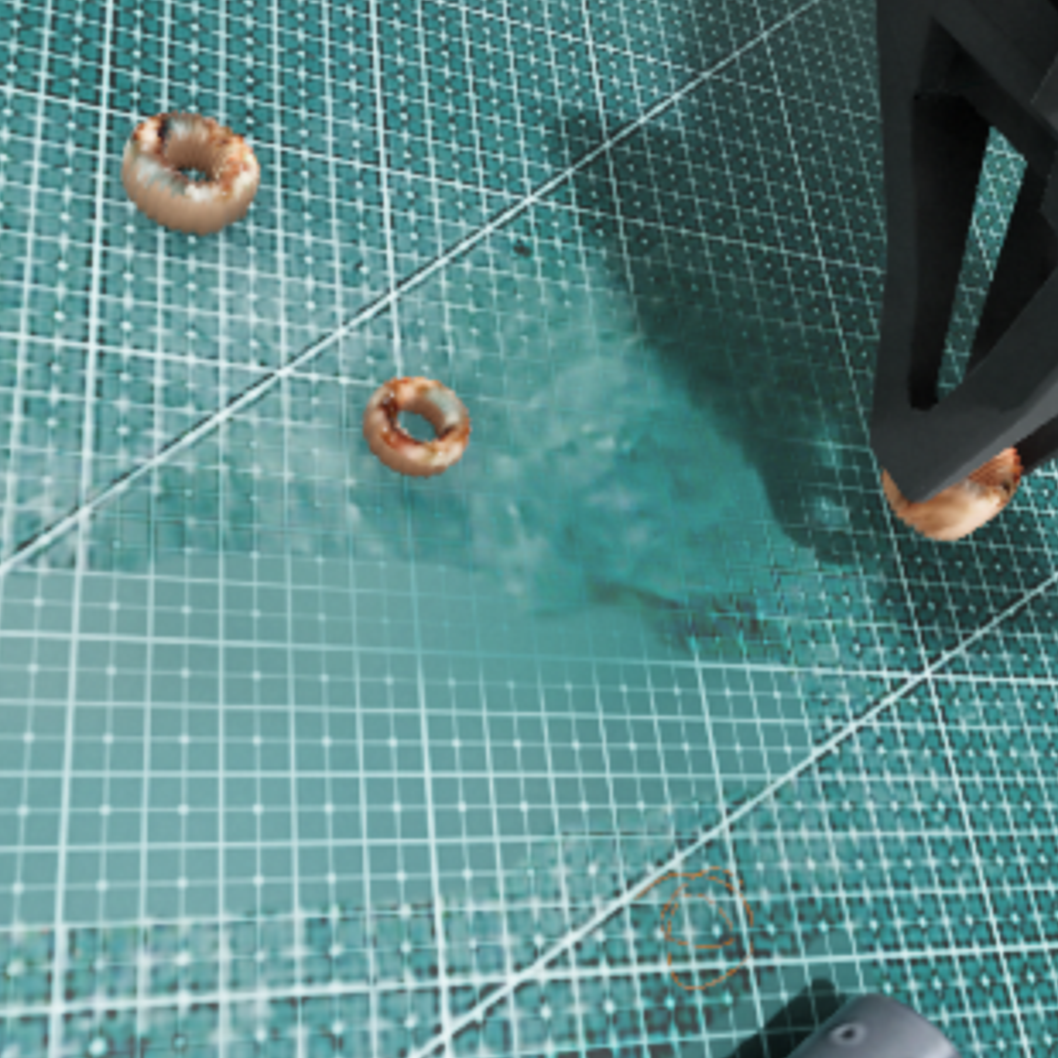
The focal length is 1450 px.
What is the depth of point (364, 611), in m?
0.223
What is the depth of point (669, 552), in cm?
25.6
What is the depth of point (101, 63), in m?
0.254
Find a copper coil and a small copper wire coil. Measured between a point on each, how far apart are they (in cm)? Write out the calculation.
Copper coil: at (183, 135), depth ≈ 24.2 cm
Small copper wire coil: at (453, 419), depth ≈ 24.1 cm
Gap in the image plane ≈ 6.6 cm
Depth gap = 24.2 - 24.1 = 0.1 cm
Straight-line distance = sqrt(gap in the image plane^2 + depth gap^2) = sqrt(6.6^2 + 0.1^2) = 6.6 cm
